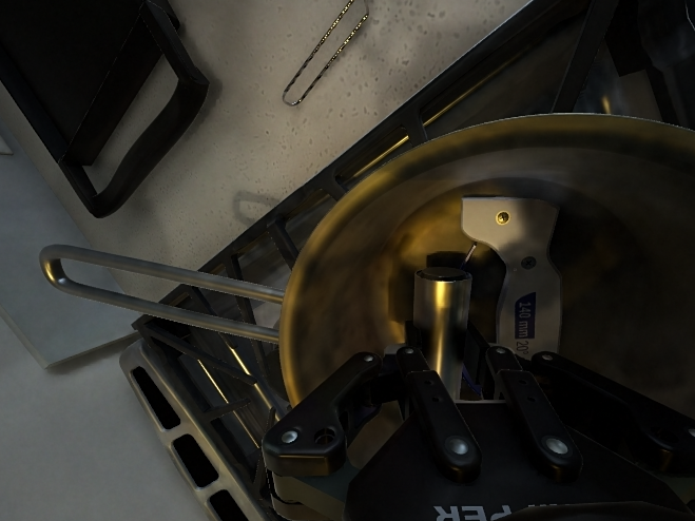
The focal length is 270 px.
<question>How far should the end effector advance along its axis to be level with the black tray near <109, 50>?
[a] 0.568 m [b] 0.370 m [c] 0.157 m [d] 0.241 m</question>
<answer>c</answer>
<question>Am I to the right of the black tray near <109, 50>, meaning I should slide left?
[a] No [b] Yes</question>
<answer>b</answer>
